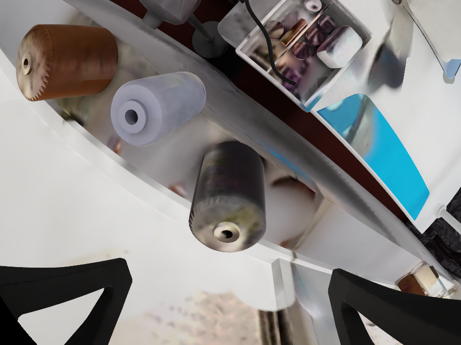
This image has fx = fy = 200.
is the black thread cone seen at <239, 215> thinner than 1.3 inches across Answer: No
